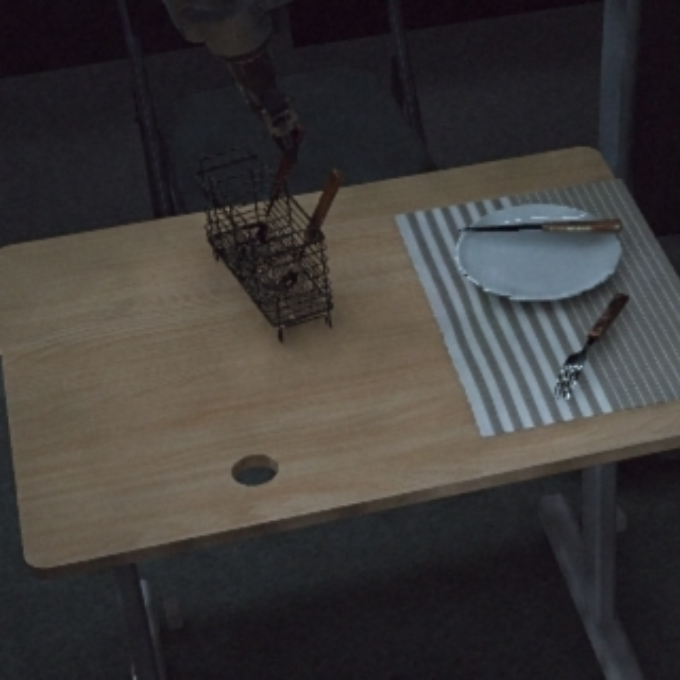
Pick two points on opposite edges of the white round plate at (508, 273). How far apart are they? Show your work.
Actual span ≈ 19.3 cm
Opposite edges: (459, 266), (618, 266)
Span in the image = 618 - 459 = 159 px
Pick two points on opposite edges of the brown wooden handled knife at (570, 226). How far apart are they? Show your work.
Actual span ≈ 16.9 cm
Opposite edges: (487, 226), (622, 226)
Span in the image = 622 - 487 = 135 px
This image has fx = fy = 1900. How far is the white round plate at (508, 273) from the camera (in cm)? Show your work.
Distance from the camera = focal length × actual span / span in the image = 1900 × 19.3 / 159 = 230.6 cm
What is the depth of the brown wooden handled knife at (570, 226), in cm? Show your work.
Distance from the camera = focal length × actual span / span in the image = 1900 × 16.9 / 135 = 237.9 cm
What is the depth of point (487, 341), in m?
2.209
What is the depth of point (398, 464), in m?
2.045
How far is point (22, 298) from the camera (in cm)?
229.5
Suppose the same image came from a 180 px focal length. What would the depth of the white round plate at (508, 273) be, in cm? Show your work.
Distance from the camera = focal length × actual span / span in the image = 180 × 19.3 / 159 = 21.8 cm
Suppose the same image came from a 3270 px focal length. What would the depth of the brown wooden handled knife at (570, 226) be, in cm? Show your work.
Distance from the camera = focal length × actual span / span in the image = 3270 × 16.9 / 135 = 409.4 cm
